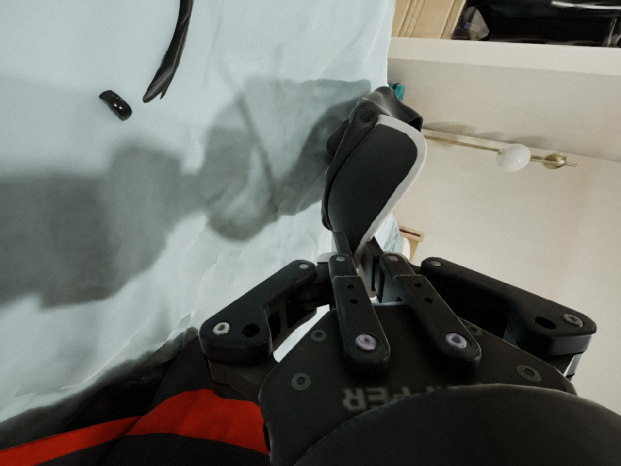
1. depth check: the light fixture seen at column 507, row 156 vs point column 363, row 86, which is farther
I think the light fixture seen at column 507, row 156.
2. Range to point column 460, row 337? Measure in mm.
Approximately 72 mm.
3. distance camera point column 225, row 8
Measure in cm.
That's 13.3 cm.
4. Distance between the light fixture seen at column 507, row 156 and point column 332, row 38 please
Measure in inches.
Estimated: 66.8 in.
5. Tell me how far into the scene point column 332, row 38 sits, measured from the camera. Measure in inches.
8.6 in.
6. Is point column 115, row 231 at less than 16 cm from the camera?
Yes.
